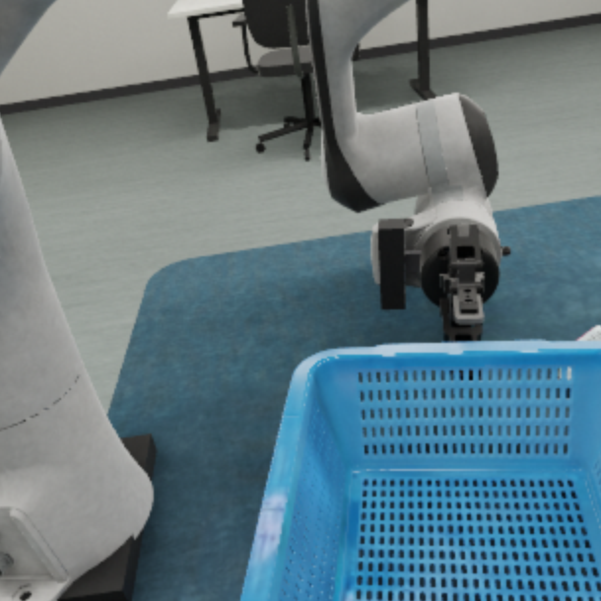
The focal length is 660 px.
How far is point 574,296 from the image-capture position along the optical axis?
29.97 inches

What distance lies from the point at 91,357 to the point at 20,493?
5.944 ft

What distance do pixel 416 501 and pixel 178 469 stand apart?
22.0 centimetres

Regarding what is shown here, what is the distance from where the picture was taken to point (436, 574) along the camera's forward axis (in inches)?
18.30

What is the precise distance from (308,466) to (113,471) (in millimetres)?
155

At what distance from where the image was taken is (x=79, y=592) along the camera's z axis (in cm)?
47.0

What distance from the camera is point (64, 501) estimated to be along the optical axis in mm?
465

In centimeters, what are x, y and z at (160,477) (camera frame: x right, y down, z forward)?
(-12.8, 16.2, 59.5)

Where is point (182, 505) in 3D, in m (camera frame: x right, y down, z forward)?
(-0.102, 0.177, 0.562)

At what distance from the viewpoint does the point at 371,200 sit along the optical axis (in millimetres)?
718

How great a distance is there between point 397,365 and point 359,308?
0.276 meters

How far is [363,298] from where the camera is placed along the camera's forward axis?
821mm

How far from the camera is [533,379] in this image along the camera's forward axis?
51.5 centimetres

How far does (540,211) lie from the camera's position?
0.966 m

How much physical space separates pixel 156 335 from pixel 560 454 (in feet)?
1.595

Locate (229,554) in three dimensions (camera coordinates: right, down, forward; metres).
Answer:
(-0.056, 0.201, 0.510)

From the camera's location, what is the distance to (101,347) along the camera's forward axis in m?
2.232
